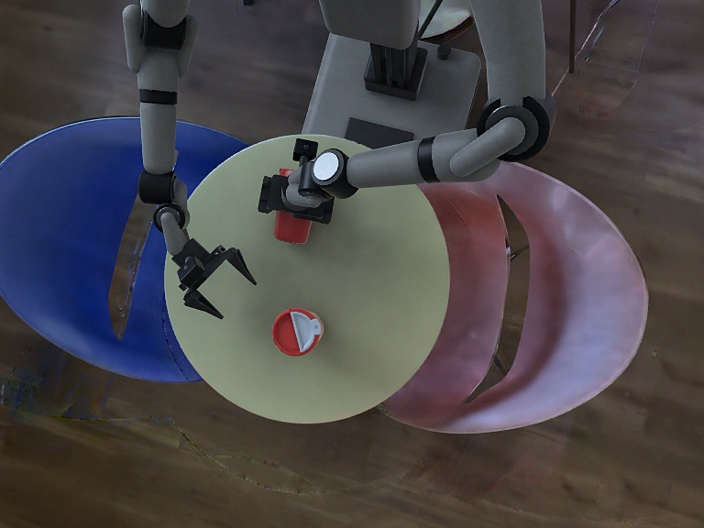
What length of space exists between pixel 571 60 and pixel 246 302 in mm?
1288

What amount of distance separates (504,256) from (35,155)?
3.541 feet

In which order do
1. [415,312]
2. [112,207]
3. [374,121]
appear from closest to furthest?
[415,312] → [112,207] → [374,121]

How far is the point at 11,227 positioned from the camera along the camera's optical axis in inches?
46.08

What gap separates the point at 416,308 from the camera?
1106 mm

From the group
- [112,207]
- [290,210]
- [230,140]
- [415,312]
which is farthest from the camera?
[112,207]

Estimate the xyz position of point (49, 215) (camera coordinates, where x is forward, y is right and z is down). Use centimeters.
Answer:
(123.4, -68.2, -10.8)

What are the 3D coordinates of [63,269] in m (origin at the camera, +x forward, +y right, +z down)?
(1.273, -0.669, 0.012)

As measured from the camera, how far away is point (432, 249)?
1.109 metres

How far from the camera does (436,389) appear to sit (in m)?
1.296

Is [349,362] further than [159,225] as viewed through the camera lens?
Yes

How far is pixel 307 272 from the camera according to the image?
113.1 centimetres

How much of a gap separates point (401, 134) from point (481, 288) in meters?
0.532

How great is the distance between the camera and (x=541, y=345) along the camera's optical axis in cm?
122.2

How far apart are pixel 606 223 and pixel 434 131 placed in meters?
0.716

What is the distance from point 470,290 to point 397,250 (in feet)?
1.173

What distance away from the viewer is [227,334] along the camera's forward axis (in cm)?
113.9

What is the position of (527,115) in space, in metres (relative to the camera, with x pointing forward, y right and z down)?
(0.649, 0.208, -0.175)

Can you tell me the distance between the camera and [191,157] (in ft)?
4.407

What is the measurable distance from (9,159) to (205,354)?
56.5cm

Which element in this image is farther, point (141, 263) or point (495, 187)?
point (141, 263)

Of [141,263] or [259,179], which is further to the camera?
[141,263]

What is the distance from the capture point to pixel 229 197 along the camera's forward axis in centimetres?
115.5
